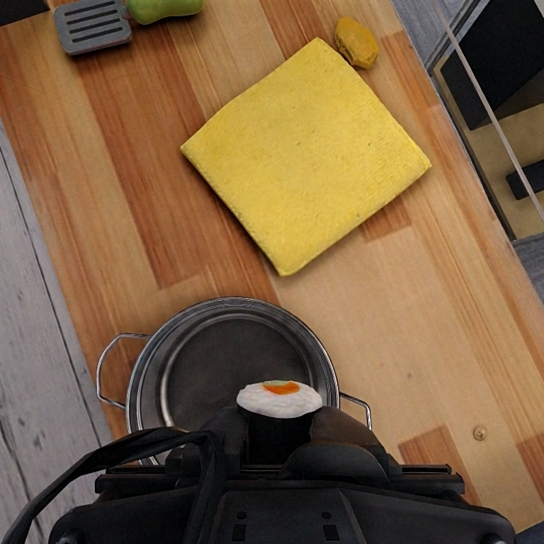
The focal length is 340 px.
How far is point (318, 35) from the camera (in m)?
0.218
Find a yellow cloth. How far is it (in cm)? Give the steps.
Location: (301, 193)
Opposite edges: (232, 213), (377, 97)
Span in pixels = √((377 − 232)² + (213 − 97)²) = 186 px
Actual span ≈ 11.0 cm
Distance from the camera = focal length × actual span ÷ span in pixels = 340 × 11.0 ÷ 186 = 20.1 cm
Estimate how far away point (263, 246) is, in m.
0.192
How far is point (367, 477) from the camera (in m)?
0.086
